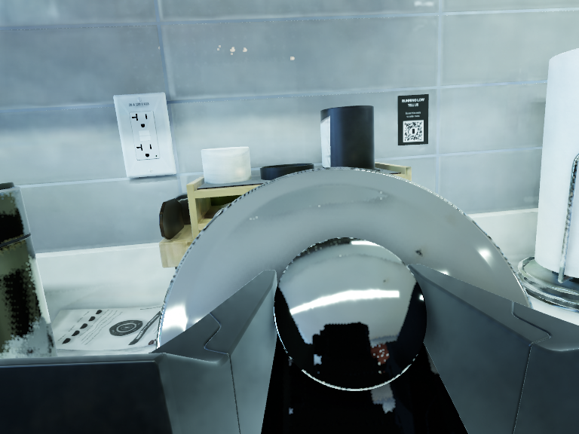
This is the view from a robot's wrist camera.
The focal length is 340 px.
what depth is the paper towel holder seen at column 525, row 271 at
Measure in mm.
Approximately 504 millimetres.
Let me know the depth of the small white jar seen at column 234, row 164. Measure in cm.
Approximately 42.4 centimetres.
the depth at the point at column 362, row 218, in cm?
Approximately 12.9 centimetres.
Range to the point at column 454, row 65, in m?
Approximately 0.522 metres.
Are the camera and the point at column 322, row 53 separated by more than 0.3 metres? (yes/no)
Yes.
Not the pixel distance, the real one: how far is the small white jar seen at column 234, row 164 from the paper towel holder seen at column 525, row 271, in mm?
Approximately 448 millimetres.
